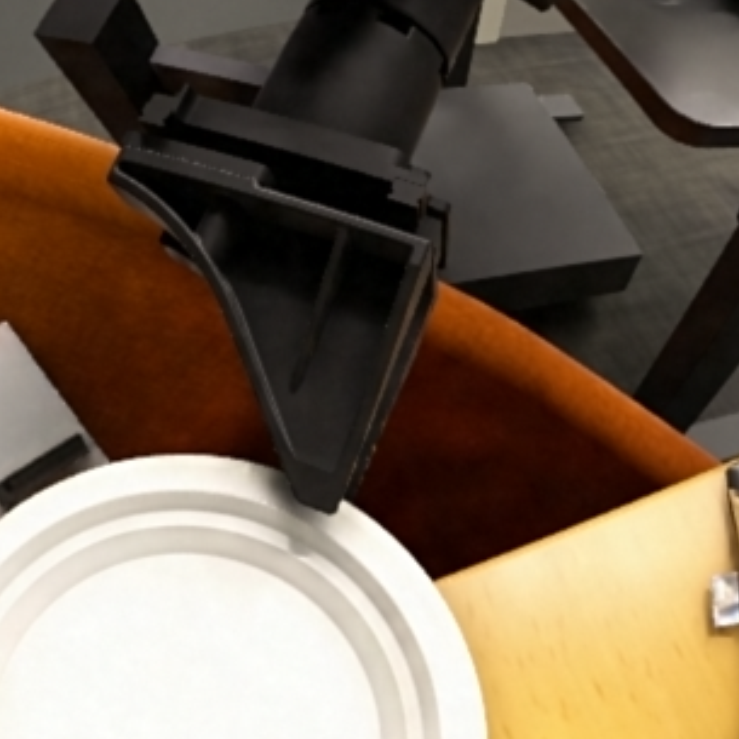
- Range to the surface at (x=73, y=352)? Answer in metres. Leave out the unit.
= 0.389
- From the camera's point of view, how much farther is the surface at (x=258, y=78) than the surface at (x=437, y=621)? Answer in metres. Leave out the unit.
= 0.044
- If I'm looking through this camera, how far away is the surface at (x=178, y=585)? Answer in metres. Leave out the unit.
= 0.229
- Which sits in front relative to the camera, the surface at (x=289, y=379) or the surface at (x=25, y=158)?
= surface at (x=289, y=379)
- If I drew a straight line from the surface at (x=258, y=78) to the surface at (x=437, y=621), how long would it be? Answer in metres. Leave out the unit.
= 0.187
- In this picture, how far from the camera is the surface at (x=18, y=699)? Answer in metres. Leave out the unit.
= 0.204
